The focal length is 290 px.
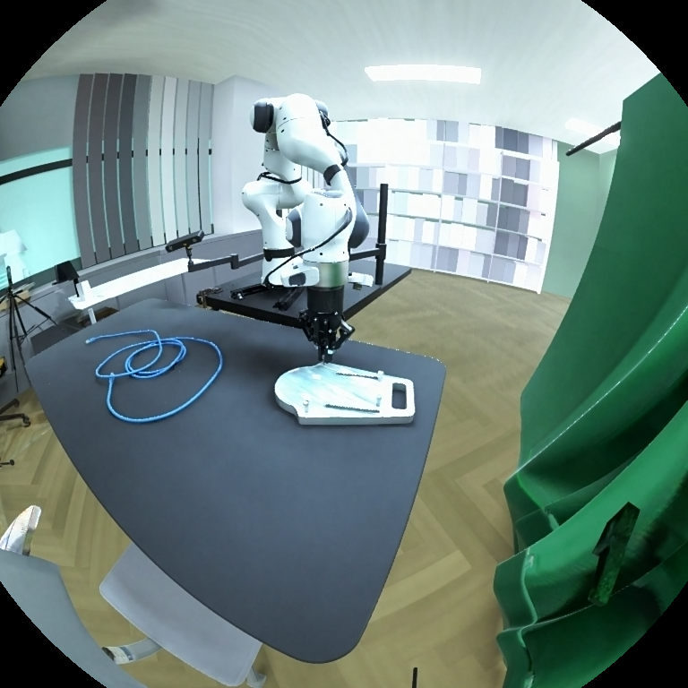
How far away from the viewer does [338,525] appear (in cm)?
33.0

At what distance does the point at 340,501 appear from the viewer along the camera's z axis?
36.5 centimetres

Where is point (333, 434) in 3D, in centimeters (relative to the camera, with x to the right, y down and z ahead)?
(-1.8, 15.7, 48.6)

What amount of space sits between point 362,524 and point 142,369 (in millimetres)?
635

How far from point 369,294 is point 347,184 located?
22.28 inches

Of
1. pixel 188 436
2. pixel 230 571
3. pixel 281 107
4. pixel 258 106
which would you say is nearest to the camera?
pixel 230 571

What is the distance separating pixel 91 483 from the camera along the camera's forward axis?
31.5 cm

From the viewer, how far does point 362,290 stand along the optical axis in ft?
3.745

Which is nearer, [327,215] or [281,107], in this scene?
[327,215]

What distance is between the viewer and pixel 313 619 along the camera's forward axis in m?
0.212

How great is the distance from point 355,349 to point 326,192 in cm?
41.5

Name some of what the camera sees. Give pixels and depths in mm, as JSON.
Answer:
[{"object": "pale green board", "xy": [333, 405], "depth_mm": 526}, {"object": "blue cable", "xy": [175, 362], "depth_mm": 642}]

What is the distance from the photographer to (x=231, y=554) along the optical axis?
0.905ft

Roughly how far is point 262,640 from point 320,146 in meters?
0.828

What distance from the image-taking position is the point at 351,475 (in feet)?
1.337

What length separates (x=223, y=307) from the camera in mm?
1045

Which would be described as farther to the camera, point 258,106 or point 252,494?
point 258,106

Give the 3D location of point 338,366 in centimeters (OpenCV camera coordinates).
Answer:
(-1.3, 5.1, 64.0)
